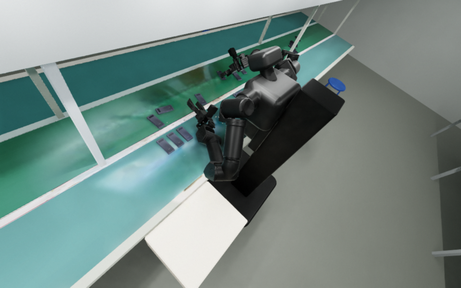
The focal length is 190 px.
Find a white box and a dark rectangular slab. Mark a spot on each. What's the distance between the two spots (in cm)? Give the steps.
White box: pixel (208, 238), depth ≈ 91.5 cm
Dark rectangular slab: pixel (166, 148), depth ≈ 108.5 cm
Offset in the image plane ≈ 51.6 cm
Depth offset = 108.5 - 91.5 = 17.0 cm
Total distance = √(offset in the image plane² + depth offset²) = √(51.6² + 17.0²) = 54.3 cm
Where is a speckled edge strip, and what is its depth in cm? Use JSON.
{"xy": [115, 157], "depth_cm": 97.9}
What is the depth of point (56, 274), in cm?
68.4
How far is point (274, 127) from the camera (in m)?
0.954
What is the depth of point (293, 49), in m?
2.006
